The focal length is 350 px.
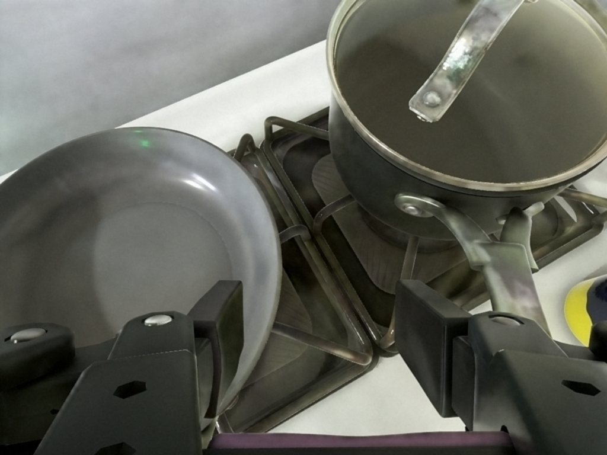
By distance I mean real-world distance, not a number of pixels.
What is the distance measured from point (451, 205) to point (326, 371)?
15.7 cm

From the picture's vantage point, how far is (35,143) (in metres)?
0.335

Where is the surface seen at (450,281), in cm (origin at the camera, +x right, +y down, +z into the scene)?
(12.3, 4.5, 29.1)

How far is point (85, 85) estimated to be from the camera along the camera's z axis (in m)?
0.311

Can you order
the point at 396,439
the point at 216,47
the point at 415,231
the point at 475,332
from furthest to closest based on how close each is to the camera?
the point at 216,47, the point at 415,231, the point at 475,332, the point at 396,439

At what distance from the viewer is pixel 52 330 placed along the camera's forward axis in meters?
0.057

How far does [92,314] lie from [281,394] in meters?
0.145

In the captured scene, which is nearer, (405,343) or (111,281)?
(405,343)

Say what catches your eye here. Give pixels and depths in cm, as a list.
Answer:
- grate (269, 121): 29.5 cm

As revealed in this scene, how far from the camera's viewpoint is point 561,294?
0.885ft

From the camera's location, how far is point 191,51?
33.4cm

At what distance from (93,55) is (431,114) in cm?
28.6

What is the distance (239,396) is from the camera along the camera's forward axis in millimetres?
266

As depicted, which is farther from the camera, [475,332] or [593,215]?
[593,215]

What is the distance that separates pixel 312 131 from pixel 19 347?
26.2cm

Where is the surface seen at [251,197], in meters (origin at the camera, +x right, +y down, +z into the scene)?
(-0.035, -0.020, 0.231)

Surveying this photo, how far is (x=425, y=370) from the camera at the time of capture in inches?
3.16

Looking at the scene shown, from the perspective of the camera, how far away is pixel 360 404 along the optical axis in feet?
0.809
